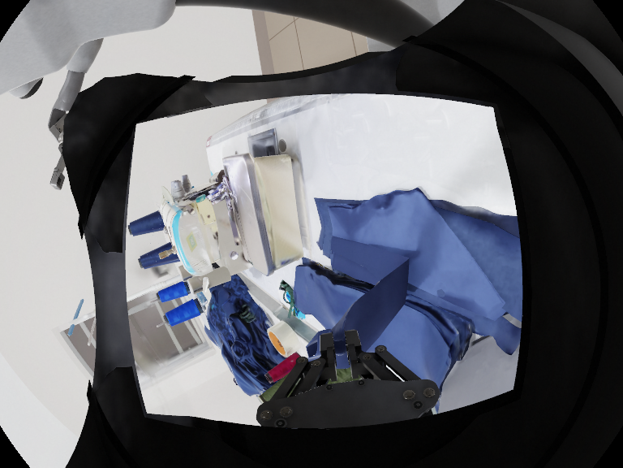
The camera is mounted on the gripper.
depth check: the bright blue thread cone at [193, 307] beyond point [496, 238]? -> yep
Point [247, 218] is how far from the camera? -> It's about 427 millimetres away.
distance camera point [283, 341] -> I'd say 595 millimetres.
